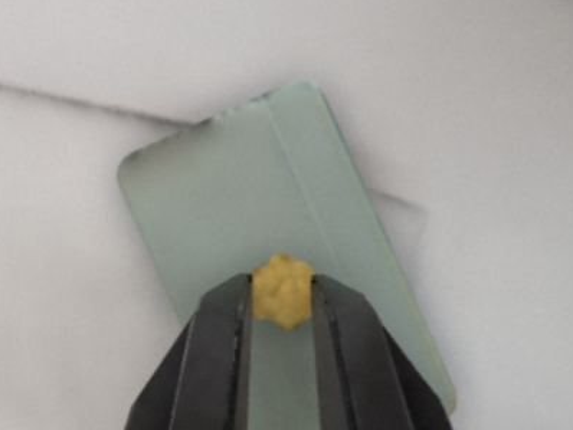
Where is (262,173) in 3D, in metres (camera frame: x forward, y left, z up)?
(0.116, 0.006, 0.010)

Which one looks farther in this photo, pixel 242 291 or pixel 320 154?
pixel 320 154

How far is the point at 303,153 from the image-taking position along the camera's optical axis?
0.116m

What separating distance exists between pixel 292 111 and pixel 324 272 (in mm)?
40

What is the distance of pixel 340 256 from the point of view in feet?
0.381

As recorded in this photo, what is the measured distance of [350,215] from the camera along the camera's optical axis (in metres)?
0.116

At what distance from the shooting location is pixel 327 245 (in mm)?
116

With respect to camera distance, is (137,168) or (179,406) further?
(137,168)

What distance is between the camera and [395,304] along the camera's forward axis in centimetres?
11.6

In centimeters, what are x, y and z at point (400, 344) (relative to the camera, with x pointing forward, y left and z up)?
(11.6, -2.8, -3.1)

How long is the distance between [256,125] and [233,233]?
0.027 m

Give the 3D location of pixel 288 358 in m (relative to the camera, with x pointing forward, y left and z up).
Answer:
(0.115, 0.000, -0.035)

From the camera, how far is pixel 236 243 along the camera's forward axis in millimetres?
115

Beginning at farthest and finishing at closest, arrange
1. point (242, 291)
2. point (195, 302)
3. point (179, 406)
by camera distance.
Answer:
point (195, 302) → point (242, 291) → point (179, 406)

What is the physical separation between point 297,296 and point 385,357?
37 millimetres

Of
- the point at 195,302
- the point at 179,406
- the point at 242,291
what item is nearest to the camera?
the point at 179,406

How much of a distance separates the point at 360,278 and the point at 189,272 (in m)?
0.041

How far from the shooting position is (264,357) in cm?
11.5

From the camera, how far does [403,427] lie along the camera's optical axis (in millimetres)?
60

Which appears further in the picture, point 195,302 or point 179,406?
point 195,302

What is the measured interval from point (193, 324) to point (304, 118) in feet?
0.199

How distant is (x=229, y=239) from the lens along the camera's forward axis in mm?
115

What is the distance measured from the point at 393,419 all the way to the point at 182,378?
2.9 centimetres
